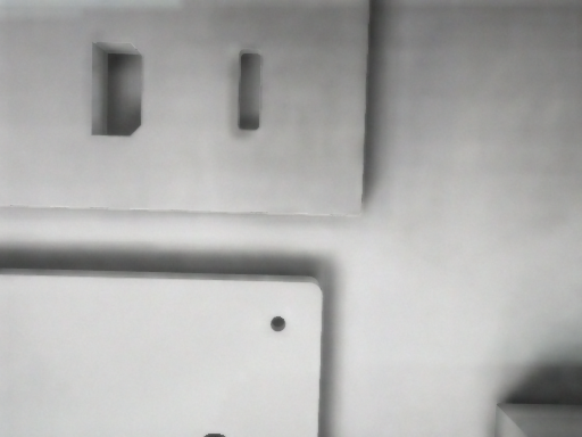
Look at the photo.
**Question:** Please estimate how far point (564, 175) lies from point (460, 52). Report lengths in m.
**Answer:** Looks like 0.038m.

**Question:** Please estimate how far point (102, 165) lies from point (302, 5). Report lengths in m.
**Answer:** Looks like 0.055m.

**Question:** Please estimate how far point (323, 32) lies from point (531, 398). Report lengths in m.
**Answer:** Looks like 0.099m.

